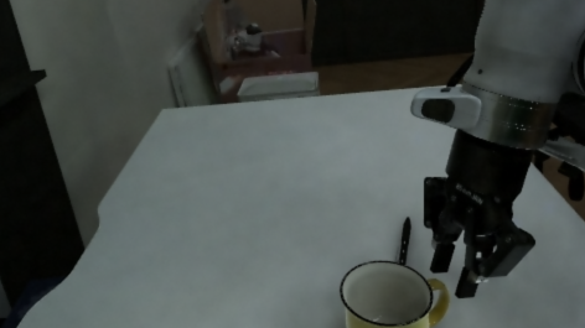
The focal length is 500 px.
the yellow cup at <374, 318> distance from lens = 63.7 centimeters
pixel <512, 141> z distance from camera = 48.6 centimeters
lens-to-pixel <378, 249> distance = 76.3 centimeters
